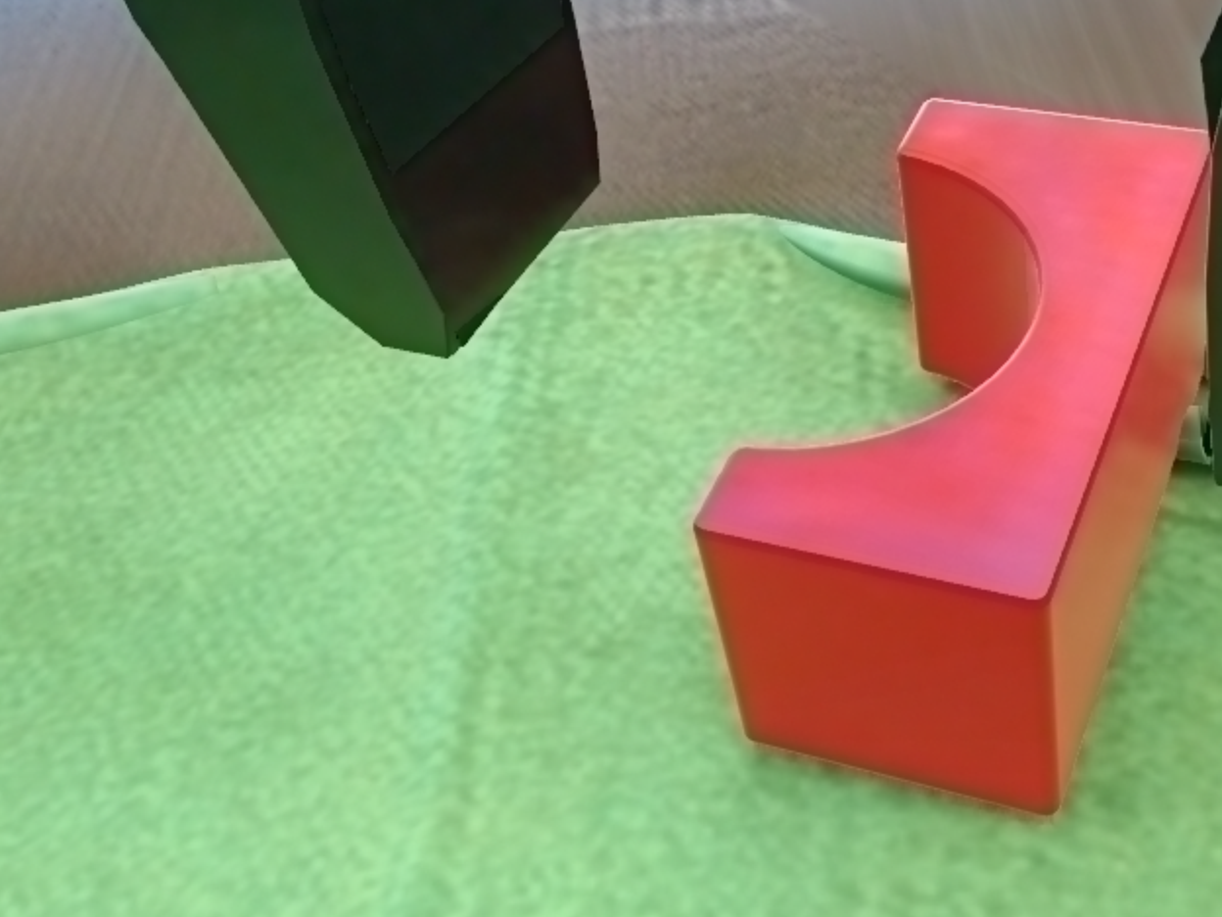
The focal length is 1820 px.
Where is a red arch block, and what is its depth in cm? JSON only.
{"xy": [1029, 283], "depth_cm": 16.5}
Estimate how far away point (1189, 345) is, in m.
0.174
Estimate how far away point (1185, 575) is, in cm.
17.0
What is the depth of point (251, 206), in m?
0.238
